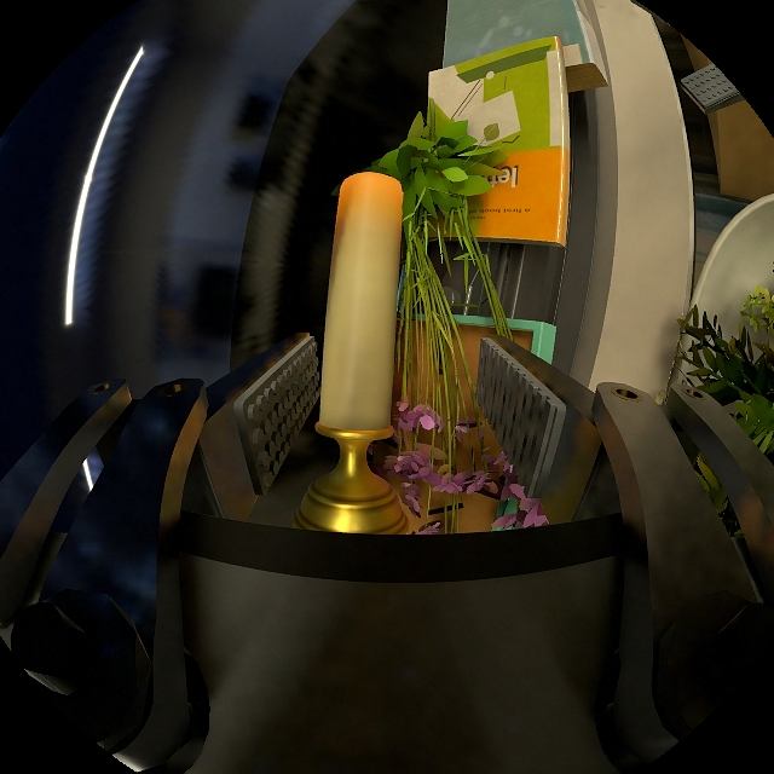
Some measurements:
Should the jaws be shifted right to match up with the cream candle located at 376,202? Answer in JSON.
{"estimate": false}

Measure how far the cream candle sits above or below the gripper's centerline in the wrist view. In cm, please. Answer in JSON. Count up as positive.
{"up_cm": 7.1}

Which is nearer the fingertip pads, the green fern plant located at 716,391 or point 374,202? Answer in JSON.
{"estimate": "point 374,202"}

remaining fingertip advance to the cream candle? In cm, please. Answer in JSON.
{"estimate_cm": 8.3}

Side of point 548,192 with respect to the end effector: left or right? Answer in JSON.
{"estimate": "right"}

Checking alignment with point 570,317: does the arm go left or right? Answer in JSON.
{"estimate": "right"}

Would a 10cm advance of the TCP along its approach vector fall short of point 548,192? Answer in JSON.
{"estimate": false}

